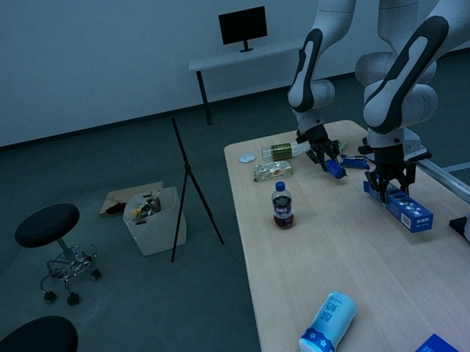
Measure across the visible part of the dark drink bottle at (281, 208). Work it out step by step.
Real size: about 5.4 cm
Endpoints: (273, 209), (291, 207)
Size in the image = sqrt((291 - 273)^2 + (209 - 207)^2) = 18 px
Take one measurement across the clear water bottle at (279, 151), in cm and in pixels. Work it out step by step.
Real size: about 19.7 cm
Endpoints: (261, 154), (305, 147)
Size in the image = sqrt((305 - 261)^2 + (154 - 147)^2) = 45 px
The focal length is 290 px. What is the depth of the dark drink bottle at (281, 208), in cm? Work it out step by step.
Depth = focal length * real size / size in the image = 290 * 5.4 / 18 = 87.0 cm
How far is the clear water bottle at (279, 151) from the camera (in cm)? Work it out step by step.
Depth = focal length * real size / size in the image = 290 * 19.7 / 45 = 127.0 cm
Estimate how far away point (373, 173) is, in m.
0.810
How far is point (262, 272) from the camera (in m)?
0.783
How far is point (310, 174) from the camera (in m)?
1.146
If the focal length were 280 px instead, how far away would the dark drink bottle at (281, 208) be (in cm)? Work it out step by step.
Depth = focal length * real size / size in the image = 280 * 5.4 / 18 = 84.0 cm
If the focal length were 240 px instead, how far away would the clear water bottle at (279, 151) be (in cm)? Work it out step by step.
Depth = focal length * real size / size in the image = 240 * 19.7 / 45 = 105.1 cm
